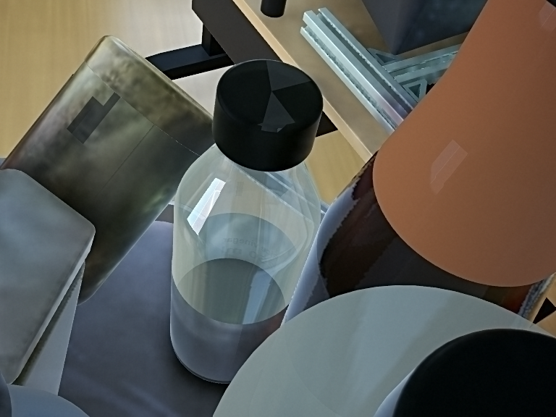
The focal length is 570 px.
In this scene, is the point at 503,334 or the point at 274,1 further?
the point at 274,1

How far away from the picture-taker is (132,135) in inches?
7.44

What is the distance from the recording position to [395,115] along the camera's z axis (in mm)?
671

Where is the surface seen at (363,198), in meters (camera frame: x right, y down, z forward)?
(0.019, -0.002, 0.129)

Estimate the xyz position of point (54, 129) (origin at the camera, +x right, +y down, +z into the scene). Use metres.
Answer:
(-0.075, -0.027, 0.192)

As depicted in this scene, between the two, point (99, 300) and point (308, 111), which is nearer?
point (308, 111)

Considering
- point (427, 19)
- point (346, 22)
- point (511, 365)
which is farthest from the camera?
point (346, 22)

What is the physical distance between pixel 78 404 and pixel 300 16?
26.49 inches

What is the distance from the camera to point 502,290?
115mm

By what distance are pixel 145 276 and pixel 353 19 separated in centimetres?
64.1

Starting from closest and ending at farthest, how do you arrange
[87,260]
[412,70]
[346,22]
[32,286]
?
1. [32,286]
2. [87,260]
3. [412,70]
4. [346,22]

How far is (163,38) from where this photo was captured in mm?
1874

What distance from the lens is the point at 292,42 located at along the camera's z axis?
77.0 cm

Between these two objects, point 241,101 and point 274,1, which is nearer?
point 241,101

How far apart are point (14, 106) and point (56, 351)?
1.599m

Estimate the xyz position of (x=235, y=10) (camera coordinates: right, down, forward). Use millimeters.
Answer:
(-78, -363, 1049)

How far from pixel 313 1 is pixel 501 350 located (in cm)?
83.6

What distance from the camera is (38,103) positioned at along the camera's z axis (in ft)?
5.278

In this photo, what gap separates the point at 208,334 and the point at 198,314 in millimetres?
13

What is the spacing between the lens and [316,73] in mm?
738

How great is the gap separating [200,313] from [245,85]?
0.314 ft

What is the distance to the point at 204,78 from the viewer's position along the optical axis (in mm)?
1786

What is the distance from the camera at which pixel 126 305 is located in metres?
0.285
